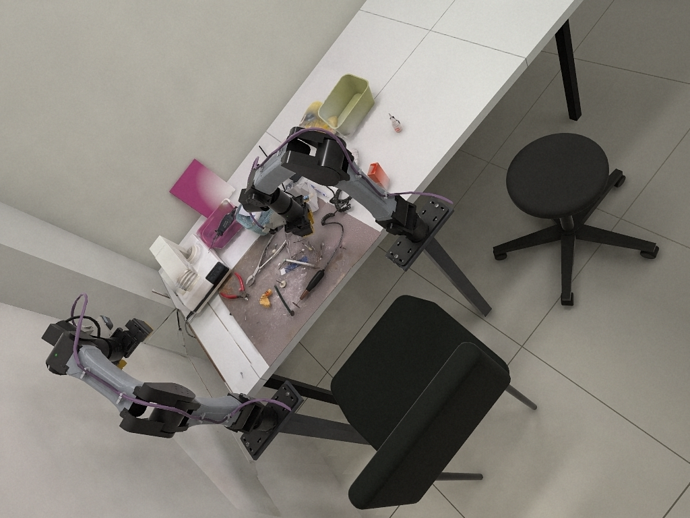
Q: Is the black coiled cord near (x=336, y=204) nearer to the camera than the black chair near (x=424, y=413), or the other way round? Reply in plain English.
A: The black chair is closer.
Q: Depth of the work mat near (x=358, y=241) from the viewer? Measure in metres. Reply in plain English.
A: The camera is 1.35 metres from the work mat near (x=358, y=241).
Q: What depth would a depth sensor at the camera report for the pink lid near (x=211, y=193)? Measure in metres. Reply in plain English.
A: It's roughly 1.70 metres from the lens.
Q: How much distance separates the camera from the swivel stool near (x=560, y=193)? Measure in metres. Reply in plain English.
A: I'd estimate 1.35 metres.
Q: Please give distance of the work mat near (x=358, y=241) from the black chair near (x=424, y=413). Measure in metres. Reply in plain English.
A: That's roughly 0.62 metres.
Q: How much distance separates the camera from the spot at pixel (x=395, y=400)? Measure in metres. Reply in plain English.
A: Close to 1.34 metres.
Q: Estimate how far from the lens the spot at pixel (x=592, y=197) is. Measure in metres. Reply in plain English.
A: 1.31 metres.
